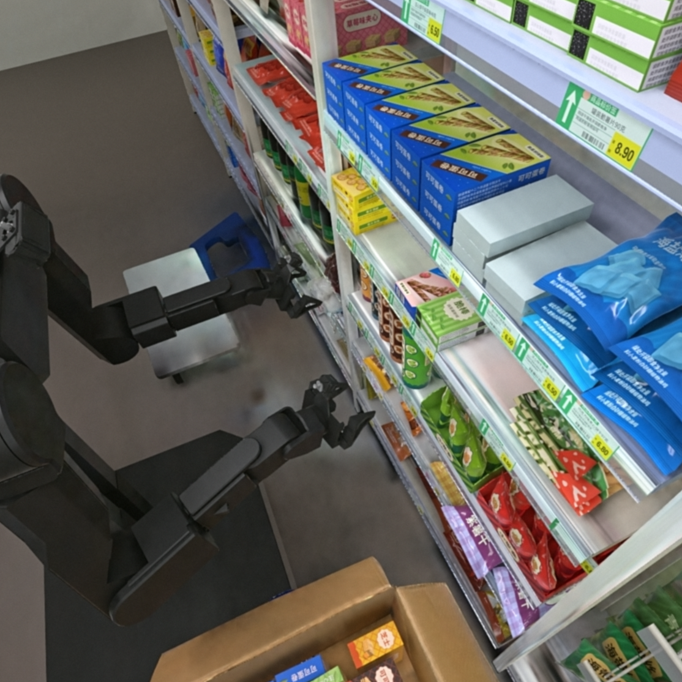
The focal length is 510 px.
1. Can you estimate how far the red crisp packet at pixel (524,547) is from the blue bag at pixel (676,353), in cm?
52.2
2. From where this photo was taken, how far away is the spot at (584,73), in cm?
40.1
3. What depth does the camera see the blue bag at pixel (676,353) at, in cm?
46.0
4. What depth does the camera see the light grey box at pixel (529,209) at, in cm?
64.3
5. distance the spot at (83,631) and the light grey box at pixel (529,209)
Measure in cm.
141.2
